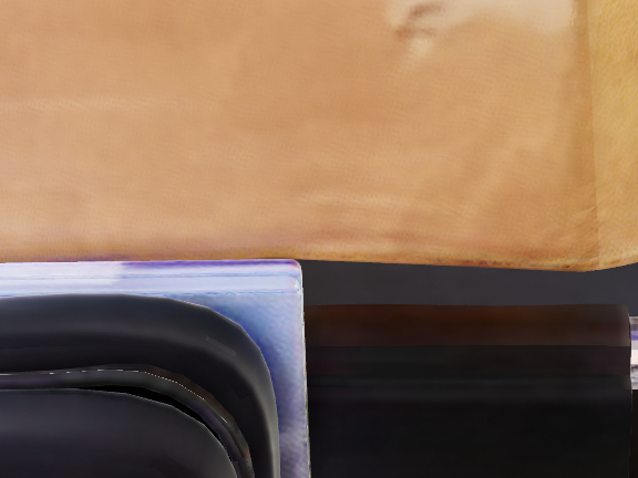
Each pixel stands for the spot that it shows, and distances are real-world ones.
Any idea how far pixel <26, 9> is from pixel <441, 384>? Tell me briefly. -> About 14.2 cm, straight-line.
Find the real distance, not the image one, between pixel <599, 163> and pixel <152, 110>. Tell me briefly. -> About 10.8 cm.
From the camera, how far is pixel <227, 48>? Tell me briefly. -> Maybe 44.9 cm.
Quick check: how far is pixel <469, 32> from pixel <325, 210>? Tell me briefly. -> 6.1 cm
Find the distance between pixel <26, 9> and the camera. Tell me briefly. -> It's about 45.7 cm away.
Is distance camera to pixel <152, 110> smaller than 100 cm? (yes/no) -> yes
